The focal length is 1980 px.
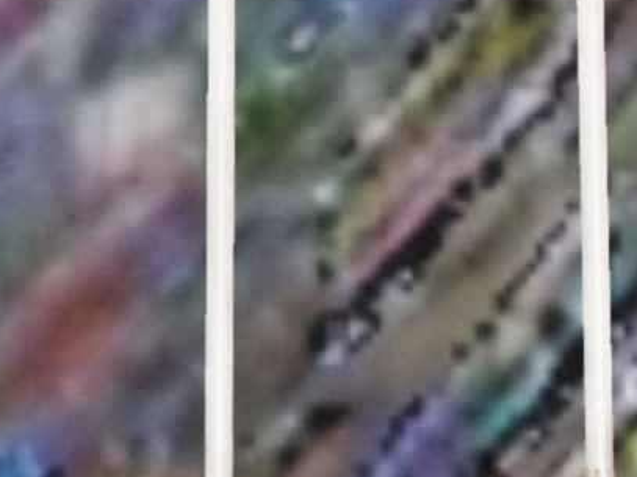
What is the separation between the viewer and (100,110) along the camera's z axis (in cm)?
19.1

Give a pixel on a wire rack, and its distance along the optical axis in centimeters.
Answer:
(590, 177), 12.8 centimeters

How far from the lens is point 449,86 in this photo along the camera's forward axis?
195mm

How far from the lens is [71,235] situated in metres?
0.188

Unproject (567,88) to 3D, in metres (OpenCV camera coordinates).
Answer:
(0.024, -0.015, 0.196)

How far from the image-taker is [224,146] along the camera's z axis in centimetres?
12.6

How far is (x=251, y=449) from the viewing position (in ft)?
0.608

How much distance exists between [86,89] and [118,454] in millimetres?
36

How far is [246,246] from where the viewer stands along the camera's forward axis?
189 millimetres

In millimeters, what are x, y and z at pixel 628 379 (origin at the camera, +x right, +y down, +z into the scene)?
(29, 13, 190)

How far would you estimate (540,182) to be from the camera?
0.193 meters

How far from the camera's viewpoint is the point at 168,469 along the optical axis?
185mm
